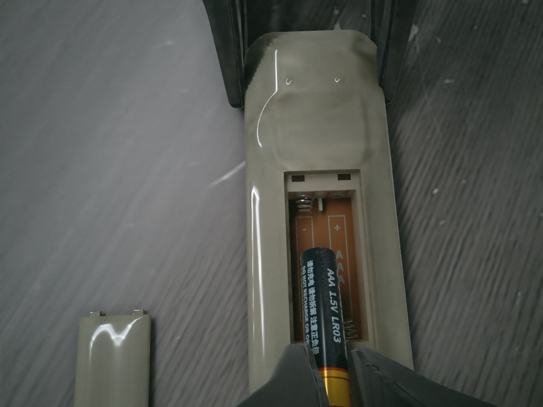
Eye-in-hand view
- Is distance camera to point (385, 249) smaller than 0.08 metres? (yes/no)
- no
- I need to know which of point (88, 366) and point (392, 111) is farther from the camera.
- point (392, 111)
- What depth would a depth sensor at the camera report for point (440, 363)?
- 0.137 metres
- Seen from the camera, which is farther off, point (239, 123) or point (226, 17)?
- point (239, 123)
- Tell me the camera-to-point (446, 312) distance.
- 0.141 metres
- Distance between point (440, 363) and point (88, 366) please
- 0.114 metres
